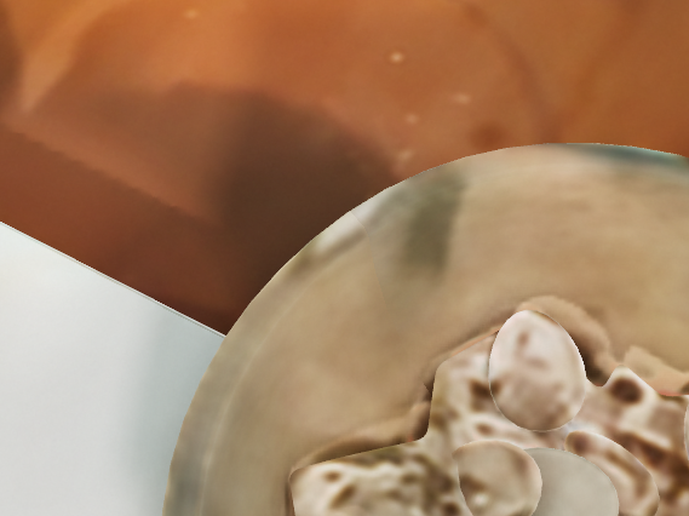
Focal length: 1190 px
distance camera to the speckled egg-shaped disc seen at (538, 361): 16.6cm
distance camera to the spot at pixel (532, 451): 16.0cm
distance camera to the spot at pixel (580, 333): 17.6cm
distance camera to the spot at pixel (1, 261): 20.6cm
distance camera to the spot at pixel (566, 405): 16.4cm
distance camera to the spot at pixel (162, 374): 19.4cm
